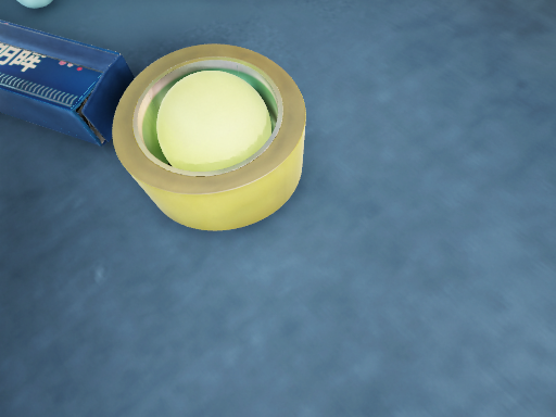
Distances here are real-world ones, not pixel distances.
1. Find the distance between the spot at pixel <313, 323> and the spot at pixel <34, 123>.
23.7 centimeters
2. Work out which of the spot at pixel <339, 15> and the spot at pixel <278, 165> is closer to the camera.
the spot at pixel <278, 165>
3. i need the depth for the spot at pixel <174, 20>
28.3 centimeters
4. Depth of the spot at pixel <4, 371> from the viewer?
17.2 centimeters
